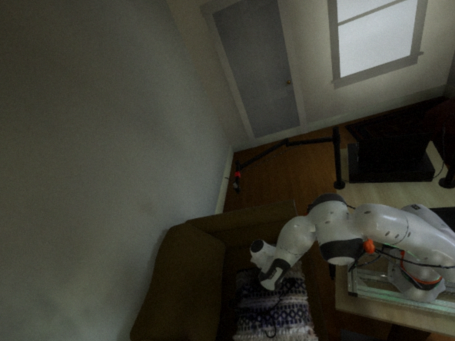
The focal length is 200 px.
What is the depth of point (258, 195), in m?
2.70
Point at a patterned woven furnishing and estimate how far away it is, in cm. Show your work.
Position in the image: (291, 321)
Opposite edges: (237, 326), (310, 308)
Apparent size = sqrt((310 - 237)^2 + (326 - 308)^2) = 75 px
True size: about 39.9 cm
Distance = focal length * true size / apparent size = 200 * 39.9 / 75 = 106.4 cm
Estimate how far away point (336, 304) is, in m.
0.90
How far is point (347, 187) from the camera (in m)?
1.36
